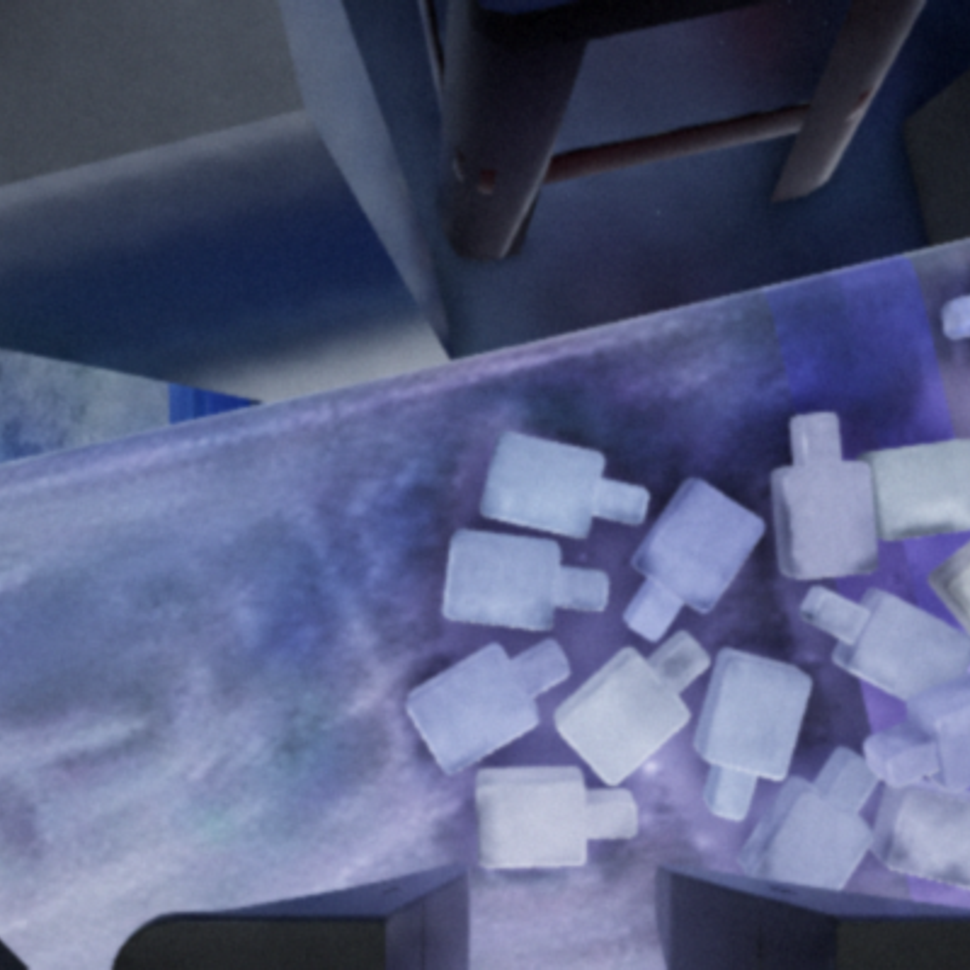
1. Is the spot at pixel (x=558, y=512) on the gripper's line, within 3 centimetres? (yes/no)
No.
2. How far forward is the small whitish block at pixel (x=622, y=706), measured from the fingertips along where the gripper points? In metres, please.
0.022 metres.
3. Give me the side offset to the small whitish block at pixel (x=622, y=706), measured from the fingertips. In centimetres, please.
Right 1.3 centimetres.
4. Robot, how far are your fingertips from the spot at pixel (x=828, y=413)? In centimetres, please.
10.1 centimetres.
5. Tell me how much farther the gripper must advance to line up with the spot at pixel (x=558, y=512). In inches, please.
0.9 inches.
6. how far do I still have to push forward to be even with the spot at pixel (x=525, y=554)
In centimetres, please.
2.3 centimetres.
